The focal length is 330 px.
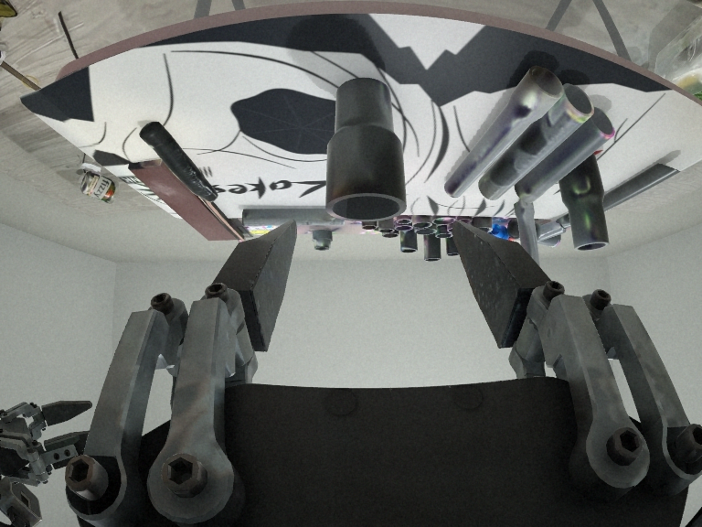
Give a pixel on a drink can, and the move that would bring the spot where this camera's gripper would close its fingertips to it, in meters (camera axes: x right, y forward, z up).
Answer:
(104,193), offset (-0.800, 0.687, 0.208)

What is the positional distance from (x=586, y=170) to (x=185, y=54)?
30.7 cm

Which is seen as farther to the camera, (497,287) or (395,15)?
(395,15)

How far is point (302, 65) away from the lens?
6.20 inches

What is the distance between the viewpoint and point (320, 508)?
0.030 m

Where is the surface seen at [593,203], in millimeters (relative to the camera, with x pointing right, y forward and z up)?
(206, 219, 51)

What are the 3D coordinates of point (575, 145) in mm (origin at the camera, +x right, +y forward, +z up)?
(163, 186, 86)

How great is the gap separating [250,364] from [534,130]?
220 mm

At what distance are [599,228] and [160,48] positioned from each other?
1.093 ft

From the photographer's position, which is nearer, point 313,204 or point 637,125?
point 637,125

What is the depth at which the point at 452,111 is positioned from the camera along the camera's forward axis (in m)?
0.198

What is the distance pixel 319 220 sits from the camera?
0.382 metres

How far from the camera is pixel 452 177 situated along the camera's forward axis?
28.3 centimetres

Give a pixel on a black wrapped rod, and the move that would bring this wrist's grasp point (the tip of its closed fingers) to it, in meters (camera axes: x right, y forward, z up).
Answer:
(153, 138), offset (-0.156, 0.066, 0.076)

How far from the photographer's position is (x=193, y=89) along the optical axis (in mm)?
166

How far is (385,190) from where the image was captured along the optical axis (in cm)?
15.2

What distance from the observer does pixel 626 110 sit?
158mm

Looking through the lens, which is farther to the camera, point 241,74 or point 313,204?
point 313,204

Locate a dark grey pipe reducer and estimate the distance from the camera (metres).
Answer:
(368,155), 0.154 metres

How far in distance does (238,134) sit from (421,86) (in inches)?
5.44
